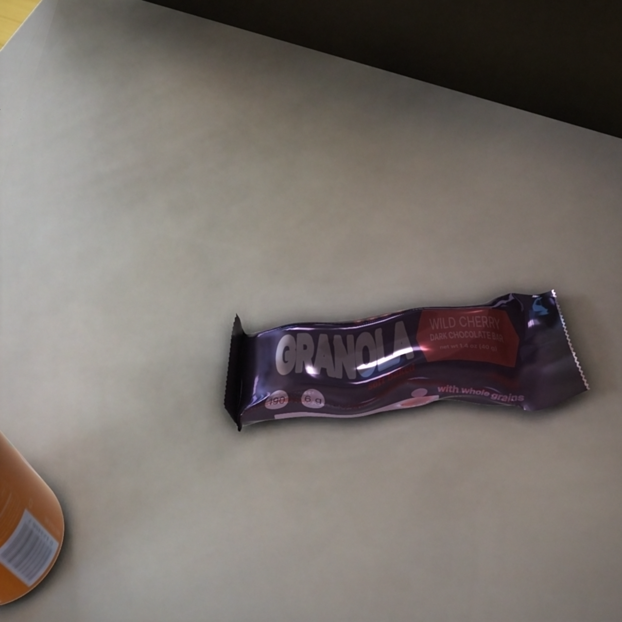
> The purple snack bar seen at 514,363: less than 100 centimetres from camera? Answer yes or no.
Yes
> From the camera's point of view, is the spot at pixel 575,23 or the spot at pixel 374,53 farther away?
spot at pixel 374,53
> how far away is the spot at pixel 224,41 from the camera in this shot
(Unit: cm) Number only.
55.6
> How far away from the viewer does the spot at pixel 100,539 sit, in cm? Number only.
41.9
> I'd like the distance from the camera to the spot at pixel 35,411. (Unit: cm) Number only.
45.2
